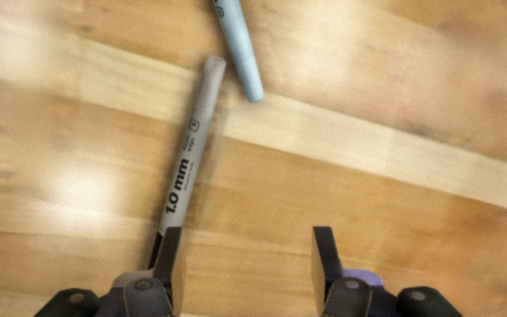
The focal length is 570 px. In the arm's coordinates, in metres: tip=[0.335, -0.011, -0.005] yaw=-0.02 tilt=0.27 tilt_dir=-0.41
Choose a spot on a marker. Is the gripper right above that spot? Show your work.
Marker: pixel (176, 205)
Where the gripper would land: (215, 168)
Offset right in the picture ≈ -0.021 m
Offset up in the picture ≈ -0.011 m
Picture right, in the arm's axes = (cos(yaw), sin(yaw)) = (cos(-0.02), sin(-0.02)) = (1.000, -0.020)
Picture up, in the arm's axes = (-sin(yaw), cos(yaw)) = (0.020, 1.000)
Move = offset right × picture right + offset up × picture up = -0.021 × (1.000, -0.020) + (-0.011) × (0.020, 1.000) = (-0.021, -0.011) m
New position = tip + move = (0.335, -0.011) + (-0.021, -0.011) = (0.314, -0.022) m
Distance to move = √((-0.021)² + (-0.011)²) = 0.024 m
Lined up (within 0.02 m)? 0.024 ≥ 0.02, so no
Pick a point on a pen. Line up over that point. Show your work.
Pen: pixel (236, 29)
Where the gripper would land: (215, 168)
Offset right in the picture ≈ 0.009 m
Offset up in the picture ≈ 0.070 m
Picture right, in the arm's axes = (cos(yaw), sin(yaw)) = (cos(-0.02), sin(-0.02)) = (1.000, -0.020)
Picture up, in the arm's axes = (-sin(yaw), cos(yaw)) = (0.020, 1.000)
Move = offset right × picture right + offset up × picture up = 0.009 × (1.000, -0.020) + 0.070 × (0.020, 1.000) = (0.010, 0.070) m
New position = tip + move = (0.335, -0.011) + (0.010, 0.070) = (0.345, 0.059) m
Distance to move = √(0.010² + 0.070²) = 0.071 m
Lined up to begin with (within 0.02 m)? 0.071 ≥ 0.02, so no
